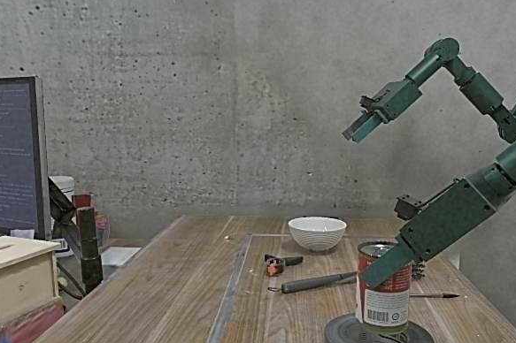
Tell me how far into the scene the wooden box near (5, 264) sits, measured from the camera. [centimetres] Reply in plain English.
Close to 76.4 cm.
I'm curious how wide the white bowl is. [centimetres] Reply in plain English.
I'd put it at 12.1 cm.
Distance of the white bowl near (312, 238) relative to the wooden box near (5, 264)? [centimetres] Reply in plain English.
Best guess: 63.3 cm.
How far from the camera would you say the white bowl is? [centimetres] Reply in plain English.
It's about 109.4 cm away.
